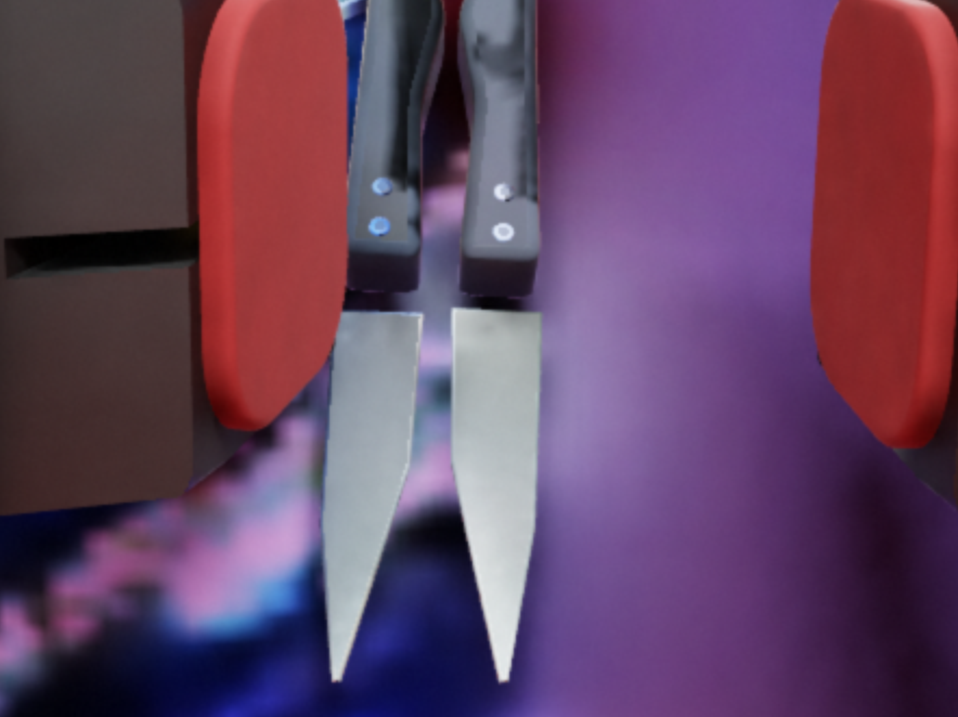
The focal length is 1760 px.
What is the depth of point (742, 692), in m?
0.17
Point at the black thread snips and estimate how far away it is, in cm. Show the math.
Pixel: (493, 79)
Endpoints: (362, 54), (536, 54)
Apparent size = 536 - 362 = 174 px
True size ≈ 2.0 cm
Distance = focal length × true size / apparent size = 1760 × 2.0 / 174 = 20.2 cm
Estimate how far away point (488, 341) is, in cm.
18.2
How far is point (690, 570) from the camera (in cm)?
17.6
